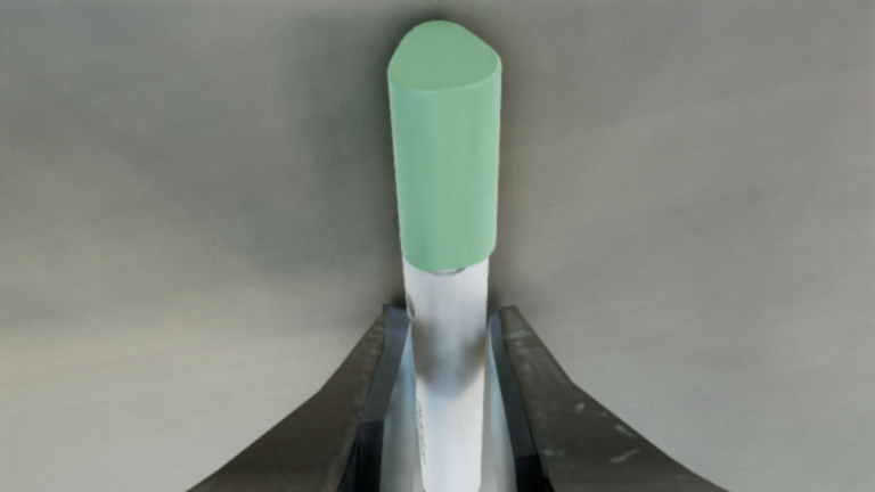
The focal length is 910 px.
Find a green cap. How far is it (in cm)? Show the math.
Pixel: (440, 88)
Opposite edges: (393, 146), (498, 146)
Span in pixels = 498 − 393 = 105 px
Physical span ≈ 1.2 cm
Distance = focal length × physical span ÷ span in pixels = 910 × 1.2 ÷ 105 = 10.4 cm
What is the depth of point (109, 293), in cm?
14.8
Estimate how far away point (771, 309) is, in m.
0.15
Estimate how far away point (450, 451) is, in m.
0.17
